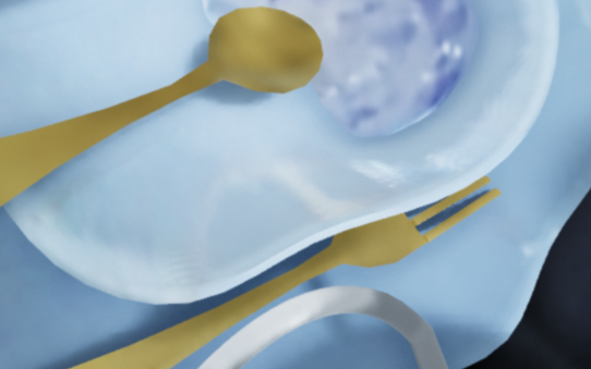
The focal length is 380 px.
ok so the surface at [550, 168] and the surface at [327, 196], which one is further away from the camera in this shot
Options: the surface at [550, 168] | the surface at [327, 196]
the surface at [550, 168]
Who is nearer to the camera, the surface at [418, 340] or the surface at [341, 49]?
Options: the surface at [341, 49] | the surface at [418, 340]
the surface at [418, 340]
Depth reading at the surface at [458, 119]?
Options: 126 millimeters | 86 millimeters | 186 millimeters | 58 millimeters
126 millimeters
